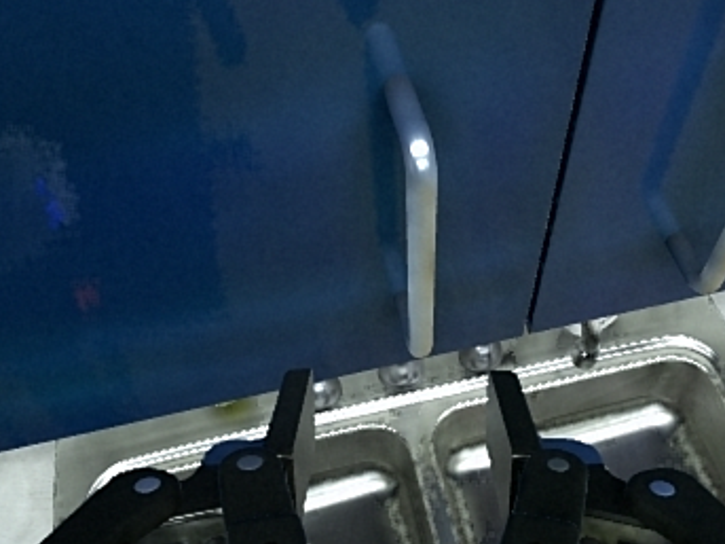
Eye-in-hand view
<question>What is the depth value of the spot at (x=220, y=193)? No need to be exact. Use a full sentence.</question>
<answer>Seen from the camera, the spot at (x=220, y=193) lies at a depth of 23cm.</answer>
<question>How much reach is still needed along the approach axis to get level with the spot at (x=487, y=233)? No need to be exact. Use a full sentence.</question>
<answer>To be level with the spot at (x=487, y=233), the gripper must still advance 9cm.</answer>
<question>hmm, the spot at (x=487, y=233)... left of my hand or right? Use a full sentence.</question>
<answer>Relative to the end effector, the spot at (x=487, y=233) falls on the right.</answer>
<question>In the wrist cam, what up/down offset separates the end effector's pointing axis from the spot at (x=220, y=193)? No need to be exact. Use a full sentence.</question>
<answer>In the end effector's frame, the spot at (x=220, y=193)'s up/down displacement from the approach line is 4cm up.</answer>
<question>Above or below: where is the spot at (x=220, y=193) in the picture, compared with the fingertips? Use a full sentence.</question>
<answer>In the picture, the spot at (x=220, y=193) is above the fingertips.</answer>
